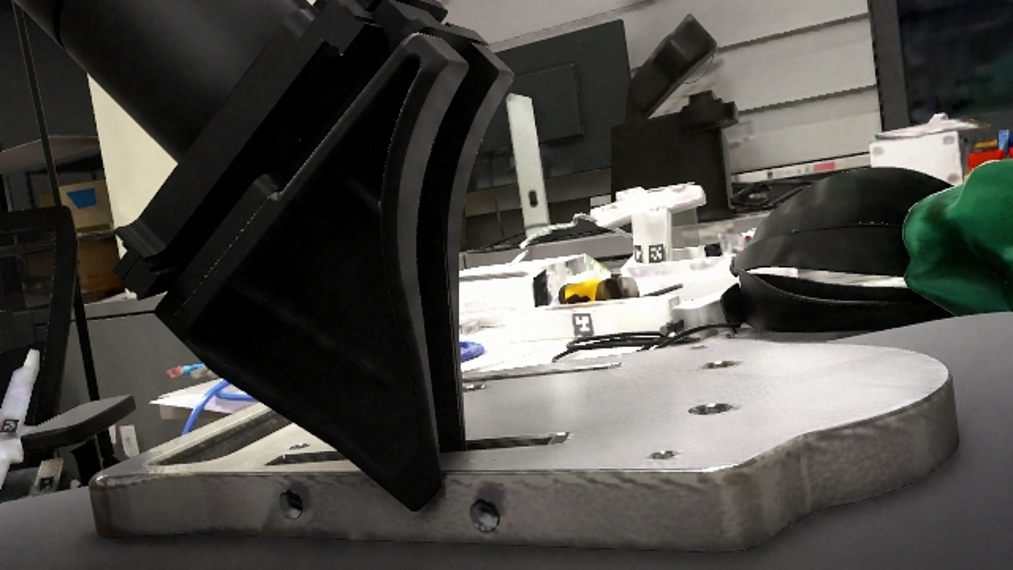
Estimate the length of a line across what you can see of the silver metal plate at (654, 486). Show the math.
Actual size ~ 27.0 cm
Opposite edges: (96, 528), (957, 415)
Apparent size = sqrt((957 - 96)**2 + (528 - 415)**2) = 868 px
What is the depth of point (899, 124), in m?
1.88
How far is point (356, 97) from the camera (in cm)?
20.5
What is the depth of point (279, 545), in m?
0.26
